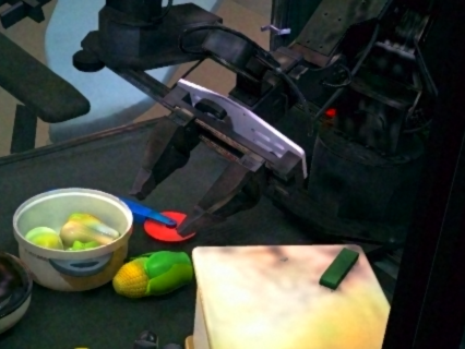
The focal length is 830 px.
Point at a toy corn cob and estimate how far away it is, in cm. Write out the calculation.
Location: (176, 265)
Edges: (155, 252), (164, 294)
Span in pixels = sqrt((164 - 155)^2 + (294 - 252)^2) = 43 px
Actual span: about 4.3 cm
Depth = focal length * actual span / span in pixels = 830 * 4.3 / 43 = 83.0 cm
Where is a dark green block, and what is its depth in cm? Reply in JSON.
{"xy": [336, 277], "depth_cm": 68.1}
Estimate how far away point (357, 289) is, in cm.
68.3
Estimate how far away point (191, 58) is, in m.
1.32
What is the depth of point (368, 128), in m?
0.94
